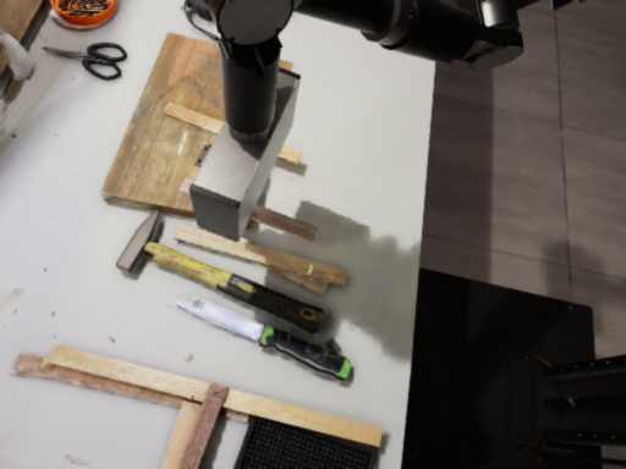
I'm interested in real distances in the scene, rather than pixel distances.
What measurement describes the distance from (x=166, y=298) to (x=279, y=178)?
0.23 m

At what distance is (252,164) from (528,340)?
2.922ft

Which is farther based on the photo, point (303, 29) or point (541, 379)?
point (541, 379)

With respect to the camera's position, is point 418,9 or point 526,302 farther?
point 526,302

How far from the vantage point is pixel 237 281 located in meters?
0.56

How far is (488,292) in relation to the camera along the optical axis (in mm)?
1057

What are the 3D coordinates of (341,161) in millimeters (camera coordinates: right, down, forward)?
(43, -109, 679)

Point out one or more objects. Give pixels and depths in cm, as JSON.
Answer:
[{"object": "green black knife", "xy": [329, 364], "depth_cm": 54.3}, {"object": "black scissors", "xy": [97, 61], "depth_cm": 67.2}, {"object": "pale pink wood strip", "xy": [303, 233], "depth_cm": 55.6}, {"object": "yellow handled hammer", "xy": [314, 314], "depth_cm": 56.0}]

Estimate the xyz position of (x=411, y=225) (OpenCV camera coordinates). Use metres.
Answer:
(0.143, -0.013, 0.656)

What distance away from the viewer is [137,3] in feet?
2.41

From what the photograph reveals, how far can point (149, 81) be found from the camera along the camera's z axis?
2.143ft

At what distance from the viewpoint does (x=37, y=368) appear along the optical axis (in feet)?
1.67

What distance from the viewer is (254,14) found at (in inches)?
10.96

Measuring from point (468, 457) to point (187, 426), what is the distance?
0.66 meters

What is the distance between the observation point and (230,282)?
56.0cm

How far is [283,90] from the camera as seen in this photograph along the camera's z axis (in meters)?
0.42

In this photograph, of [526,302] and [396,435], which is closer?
[396,435]

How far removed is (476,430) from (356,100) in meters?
0.71
